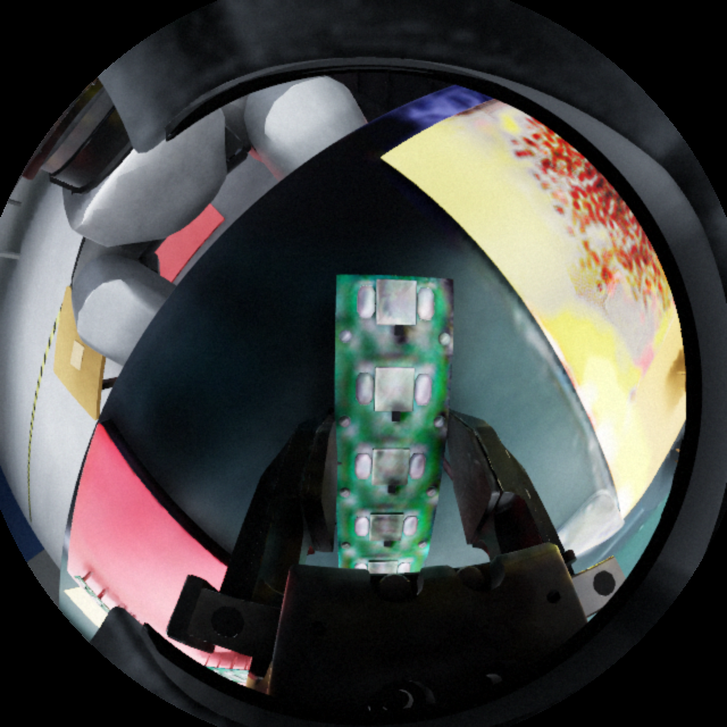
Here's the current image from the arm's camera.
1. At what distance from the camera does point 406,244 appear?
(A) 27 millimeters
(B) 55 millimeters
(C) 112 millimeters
(C) 112 millimeters
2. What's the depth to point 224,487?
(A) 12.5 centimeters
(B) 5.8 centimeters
(A) 12.5 centimeters
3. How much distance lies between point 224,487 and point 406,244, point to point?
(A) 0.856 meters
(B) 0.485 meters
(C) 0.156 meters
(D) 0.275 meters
(C) 0.156 meters
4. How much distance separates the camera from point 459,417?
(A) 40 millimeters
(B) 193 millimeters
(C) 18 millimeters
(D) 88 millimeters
(D) 88 millimeters
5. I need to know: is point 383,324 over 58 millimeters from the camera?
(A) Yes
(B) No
(A) Yes
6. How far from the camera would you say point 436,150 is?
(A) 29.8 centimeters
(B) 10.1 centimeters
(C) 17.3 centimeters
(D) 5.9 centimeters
(B) 10.1 centimeters
